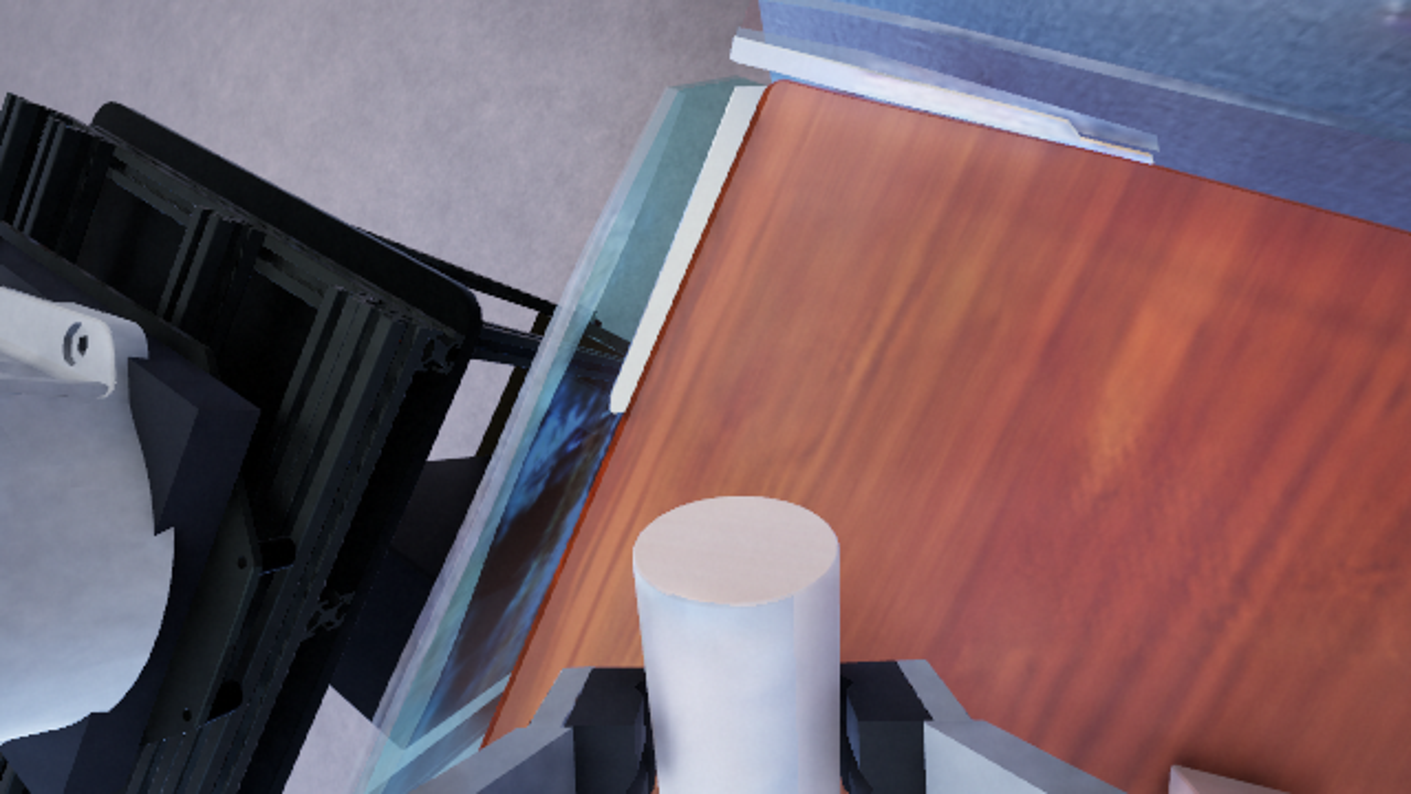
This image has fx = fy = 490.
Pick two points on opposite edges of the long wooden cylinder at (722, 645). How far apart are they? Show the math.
Actual size ≈ 2.7 cm
Endpoints: (642, 645), (839, 645)
Size in pixels = 839 - 642 = 197 px
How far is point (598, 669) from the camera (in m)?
0.079
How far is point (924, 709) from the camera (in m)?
0.065
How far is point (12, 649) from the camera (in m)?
0.152
